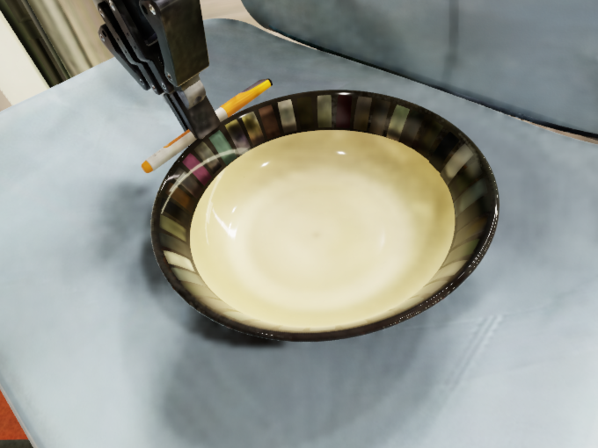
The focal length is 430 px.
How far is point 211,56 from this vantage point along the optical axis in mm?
442

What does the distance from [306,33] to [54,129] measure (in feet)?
0.90

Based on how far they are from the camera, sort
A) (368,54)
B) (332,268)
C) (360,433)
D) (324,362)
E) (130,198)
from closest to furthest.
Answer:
(360,433)
(324,362)
(332,268)
(130,198)
(368,54)

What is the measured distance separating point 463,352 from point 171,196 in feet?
0.64

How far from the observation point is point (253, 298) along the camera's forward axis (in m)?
0.27

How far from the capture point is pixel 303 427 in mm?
234

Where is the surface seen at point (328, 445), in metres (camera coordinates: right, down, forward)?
(0.014, 0.112, 0.226)

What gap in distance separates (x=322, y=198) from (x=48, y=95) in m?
0.27

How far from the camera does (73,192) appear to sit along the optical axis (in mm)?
344

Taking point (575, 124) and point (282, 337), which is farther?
point (575, 124)

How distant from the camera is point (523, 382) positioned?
0.22 metres

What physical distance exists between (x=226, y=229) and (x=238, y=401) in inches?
4.50

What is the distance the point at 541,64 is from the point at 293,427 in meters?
0.31

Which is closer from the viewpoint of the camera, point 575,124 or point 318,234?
point 318,234

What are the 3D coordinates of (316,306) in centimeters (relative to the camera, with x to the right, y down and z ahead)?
(0.9, 4.8, 26.0)

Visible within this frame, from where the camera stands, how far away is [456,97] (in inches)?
15.62

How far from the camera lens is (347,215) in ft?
1.00

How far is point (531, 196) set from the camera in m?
0.31

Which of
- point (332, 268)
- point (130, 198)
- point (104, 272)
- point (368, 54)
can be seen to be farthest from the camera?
point (368, 54)

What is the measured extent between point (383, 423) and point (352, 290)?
72 millimetres

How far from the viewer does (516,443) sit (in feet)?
0.66

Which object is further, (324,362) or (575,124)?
(575,124)

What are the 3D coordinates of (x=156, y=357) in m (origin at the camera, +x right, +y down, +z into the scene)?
(-0.090, 0.083, 0.266)
